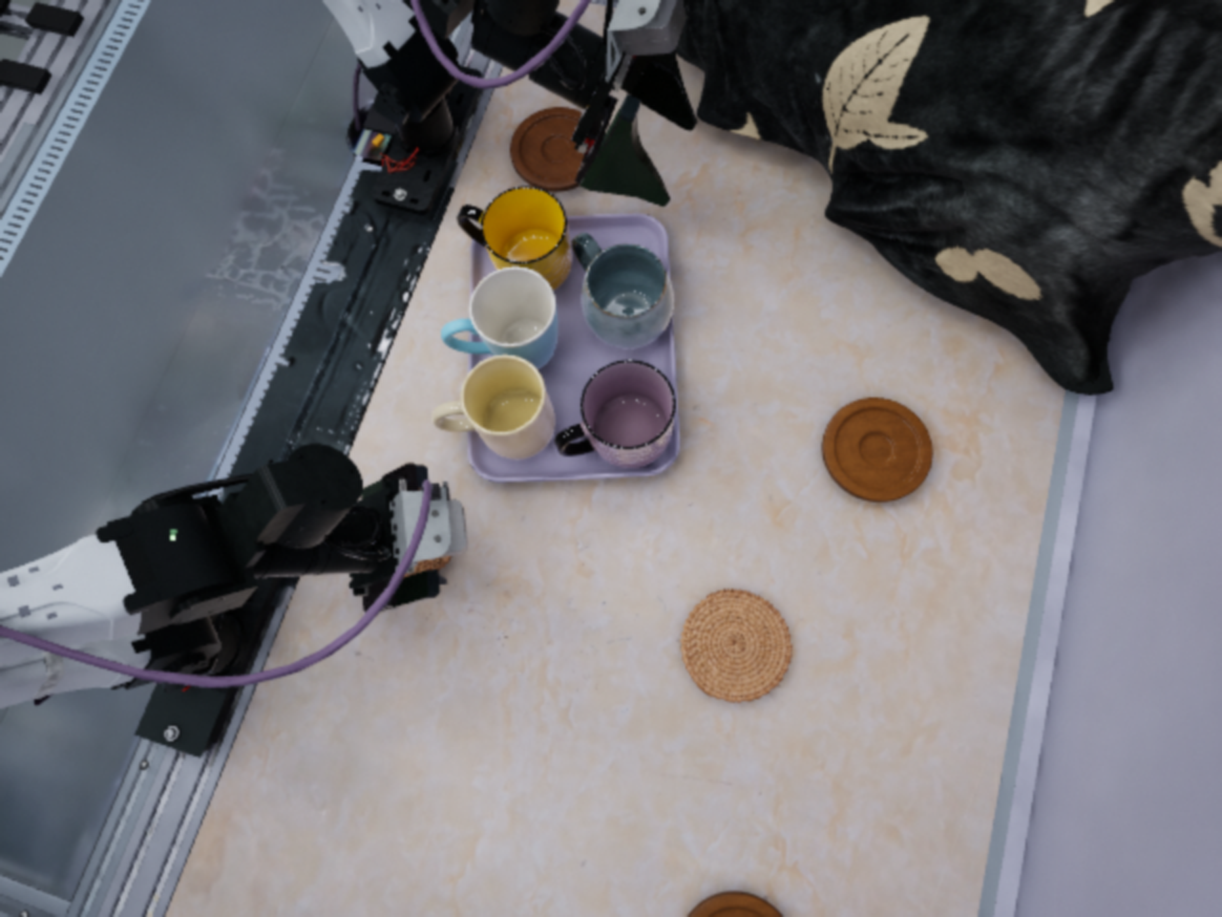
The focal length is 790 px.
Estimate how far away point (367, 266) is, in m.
0.900
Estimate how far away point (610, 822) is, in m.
0.737
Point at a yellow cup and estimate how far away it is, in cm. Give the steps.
Position in the image: (516, 232)
Opposite edges: (494, 197), (564, 278)
Size in pixels = sqrt((564 - 494)**2 + (278 - 197)**2) = 107 px
Physical size ~ 11.1 cm
Depth = focal length * physical size / size in pixels = 790 * 11.1 / 107 = 82.0 cm
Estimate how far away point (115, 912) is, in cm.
74.4
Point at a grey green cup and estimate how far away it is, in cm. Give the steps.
Position in the image: (625, 272)
Opposite edges: (618, 244), (635, 347)
Size in pixels = sqrt((635 - 618)**2 + (347 - 244)**2) = 104 px
Physical size ~ 10.5 cm
Depth = focal length * physical size / size in pixels = 790 * 10.5 / 104 = 79.8 cm
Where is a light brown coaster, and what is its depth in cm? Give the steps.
Position in the image: (739, 629)
Opposite edges: (683, 630), (790, 661)
Size in pixels = sqrt((790 - 683)**2 + (661 - 630)**2) = 111 px
Physical size ~ 10.6 cm
Depth = focal length * physical size / size in pixels = 790 * 10.6 / 111 = 75.4 cm
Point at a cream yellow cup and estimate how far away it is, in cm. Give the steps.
Position in the image: (495, 384)
Opposite edges: (484, 441), (521, 357)
Size in pixels = sqrt((521 - 484)**2 + (441 - 357)**2) = 92 px
Physical size ~ 8.9 cm
Depth = focal length * physical size / size in pixels = 790 * 8.9 / 92 = 76.4 cm
